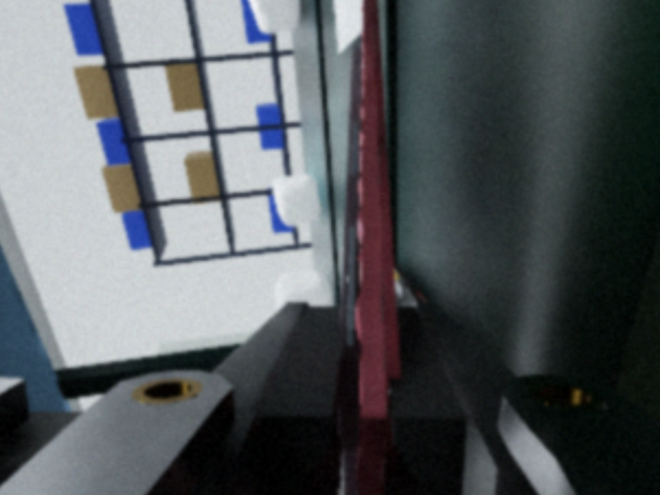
> Going by depth from the camera, is the spot at pixel (281, 353) the nearer one relative to the spot at pixel (292, 9)?
Yes
> Report the point-to-point distance between the spot at pixel (336, 312) and the spot at pixel (419, 147). [inches]
Just about 11.5 inches.
> How far is the spot at pixel (336, 312) from me, looking through this camera, in inches?
Maybe 3.9 inches.
> Check: the spot at pixel (371, 344) nearer than 5 inches to camera?
Yes
> Would the spot at pixel (419, 147) be more than 20 inches from the camera in this shot?
No
> Give the depth of the spot at pixel (474, 123) relative to the camera. [inches]
The spot at pixel (474, 123) sits about 10.9 inches away.
> Camera-to-spot at pixel (522, 75) range, in inches?
I'd say 8.9 inches.
> Give the 3D distance separating the spot at pixel (281, 353) and the spot at pixel (522, 75). [inches]
Looks like 7.6 inches.
